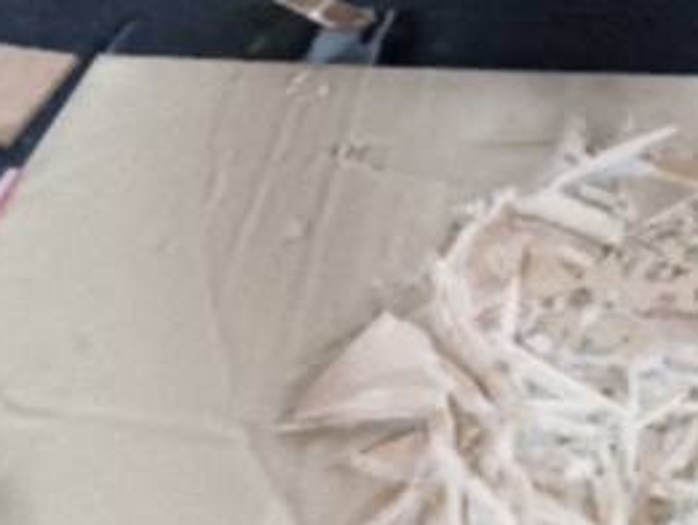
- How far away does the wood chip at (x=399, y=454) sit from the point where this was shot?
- It's about 0.107 meters away.
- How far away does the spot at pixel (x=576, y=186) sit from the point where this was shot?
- It's about 0.118 meters away.
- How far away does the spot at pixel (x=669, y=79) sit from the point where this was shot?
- It's about 0.127 meters away.
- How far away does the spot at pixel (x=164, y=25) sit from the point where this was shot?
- It's about 0.205 meters away.
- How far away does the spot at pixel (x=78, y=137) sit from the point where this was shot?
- It's about 0.184 meters away.
